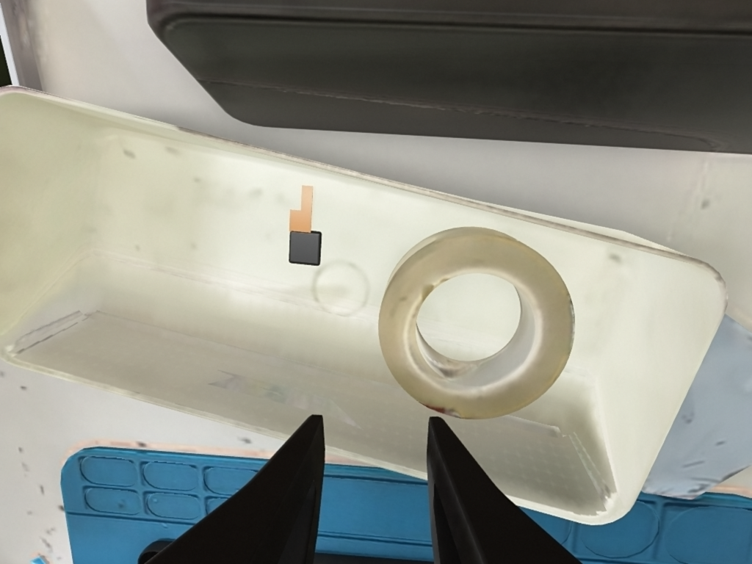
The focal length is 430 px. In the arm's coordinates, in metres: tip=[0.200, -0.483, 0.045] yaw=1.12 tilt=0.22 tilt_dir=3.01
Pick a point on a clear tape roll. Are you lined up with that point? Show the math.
Clear tape roll: pixel (423, 370)
Spot straight below the gripper: (390, 346)
Error right in the image ≈ 0.012 m
Error up in the image ≈ 0.000 m
Image right, in the arm's axes = (cos(yaw), sin(yaw)) = (cos(1.12), sin(1.12)) = (0.436, 0.900)
Image up, in the arm's axes = (-sin(yaw), cos(yaw)) = (-0.900, 0.436)
Move = error right * image right + error up * image up = 0.012 * (0.436, 0.900) + 0.000 * (-0.900, 0.436) = (0.005, 0.011) m
Target = tip + move = (0.200, -0.483) + (0.005, 0.011) = (0.205, -0.472) m
Length of the move = sqrt(0.005^2 + 0.011^2) = 0.012 m
Lined up (within 0.02 m)? 0.012 < 0.02, so yes
